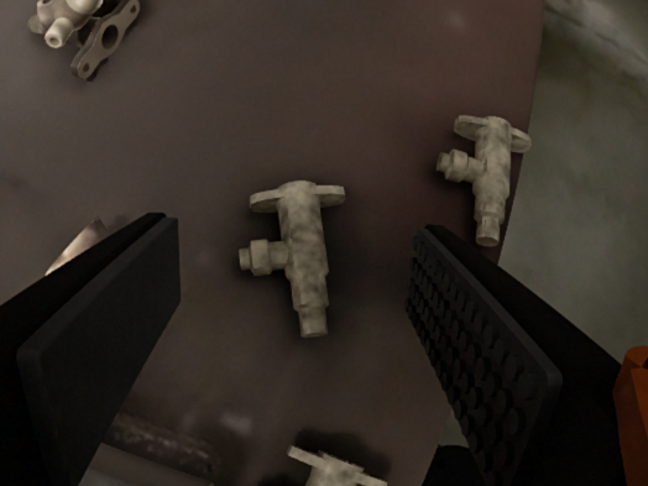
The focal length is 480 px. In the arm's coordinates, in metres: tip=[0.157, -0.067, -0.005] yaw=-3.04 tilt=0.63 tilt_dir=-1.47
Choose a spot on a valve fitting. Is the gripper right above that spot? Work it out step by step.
Valve fitting: pixel (294, 205)
Going straight down, the gripper lands at: (290, 308)
Gap right in the picture ≈ -0.001 m
Gap up in the picture ≈ 0.030 m
Picture right, in the arm's axes = (cos(yaw), sin(yaw)) = (cos(-3.04), sin(-3.04)) = (-0.995, -0.101)
Picture up, in the arm's axes = (-sin(yaw), cos(yaw)) = (0.101, -0.995)
Move = gap right × picture right + gap up × picture up = -0.001 × (-0.995, -0.101) + 0.030 × (0.101, -0.995) = (0.004, -0.030) m
Goal = tip + move = (0.157, -0.067) + (0.004, -0.030) = (0.161, -0.097) m
Distance to move = √(0.004² + (-0.030)²) = 0.030 m
Lined up (within 0.02 m)? 0.030 ≥ 0.02, so no
